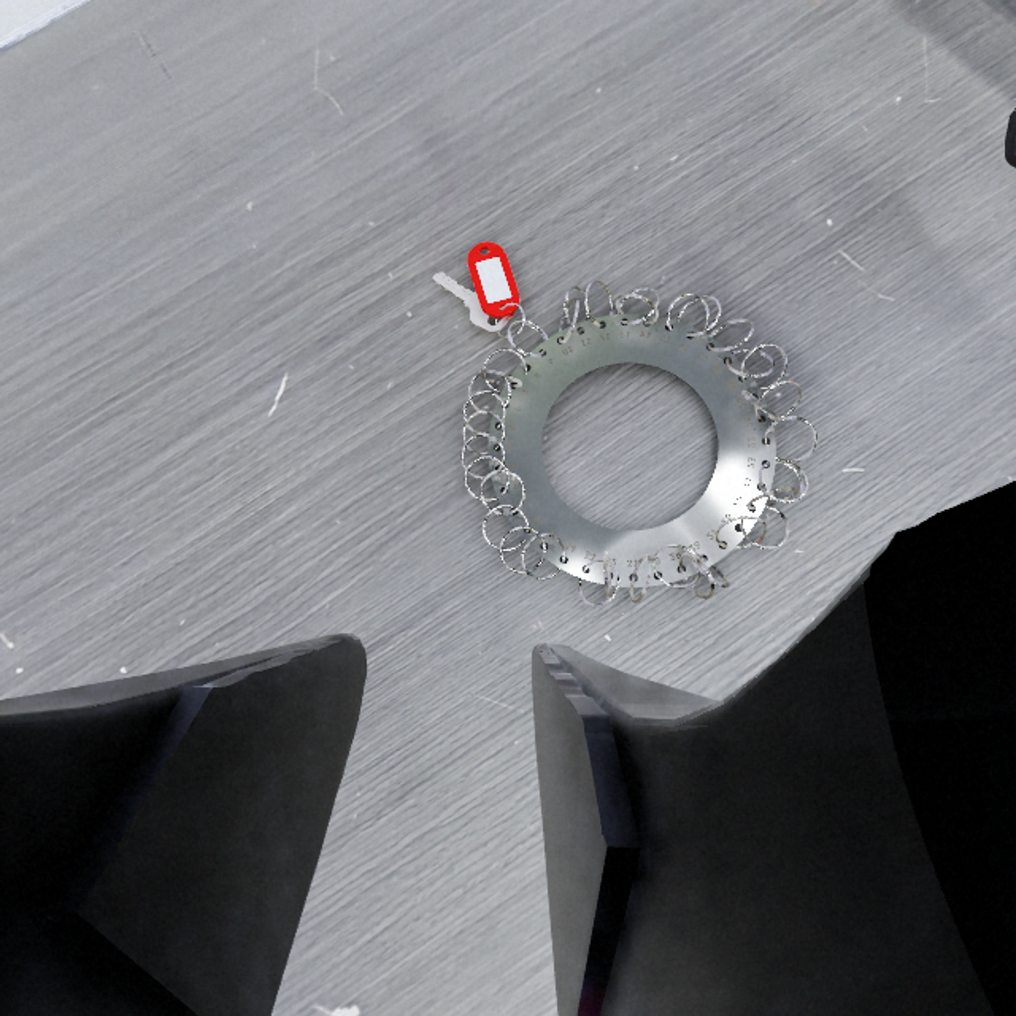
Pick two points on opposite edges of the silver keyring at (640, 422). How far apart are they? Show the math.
True span ≈ 14.8 cm
Edges: (619, 587), (657, 293)
Span in pixels = √((657 - 619)² + (587 - 293)²) = 296 px
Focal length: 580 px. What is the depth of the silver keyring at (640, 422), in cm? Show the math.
Distance = focal length · true span / span in pixels = 580 · 14.8 / 296 = 29.0 cm
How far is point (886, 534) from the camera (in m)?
0.271
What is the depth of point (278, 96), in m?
0.354
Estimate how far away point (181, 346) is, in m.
0.323
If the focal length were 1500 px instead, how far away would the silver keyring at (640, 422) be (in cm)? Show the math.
Distance = focal length · true span / span in pixels = 1500 · 14.8 / 296 = 75.0 cm
